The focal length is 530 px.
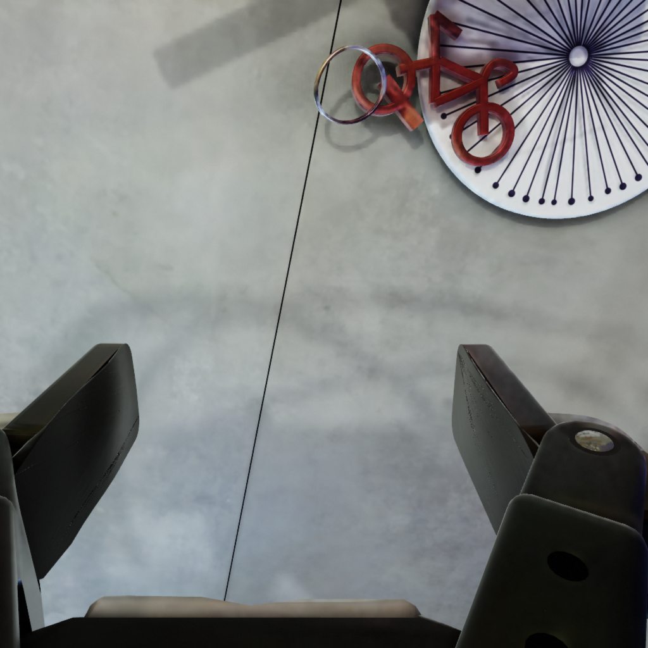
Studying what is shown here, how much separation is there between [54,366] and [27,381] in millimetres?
13

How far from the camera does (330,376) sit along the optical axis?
0.703ft

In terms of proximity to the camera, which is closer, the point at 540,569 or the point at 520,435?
the point at 540,569

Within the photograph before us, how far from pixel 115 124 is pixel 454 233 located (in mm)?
127

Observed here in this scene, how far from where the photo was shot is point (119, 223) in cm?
19.5

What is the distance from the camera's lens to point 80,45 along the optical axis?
177 millimetres

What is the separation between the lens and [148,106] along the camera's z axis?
7.21 inches

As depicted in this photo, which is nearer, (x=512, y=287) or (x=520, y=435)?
(x=520, y=435)

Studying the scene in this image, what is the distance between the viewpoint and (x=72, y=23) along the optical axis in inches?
6.89

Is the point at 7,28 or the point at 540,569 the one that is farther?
the point at 7,28

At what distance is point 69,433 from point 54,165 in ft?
0.452

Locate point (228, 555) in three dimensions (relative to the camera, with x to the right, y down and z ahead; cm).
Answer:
(-4.3, 10.4, 23.9)

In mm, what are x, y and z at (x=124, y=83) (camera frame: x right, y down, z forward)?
(-68, -82, 181)

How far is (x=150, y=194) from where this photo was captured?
0.192 metres

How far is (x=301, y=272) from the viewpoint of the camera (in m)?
0.201

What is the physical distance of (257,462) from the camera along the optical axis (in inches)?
8.86

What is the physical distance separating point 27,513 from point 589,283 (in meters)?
0.199
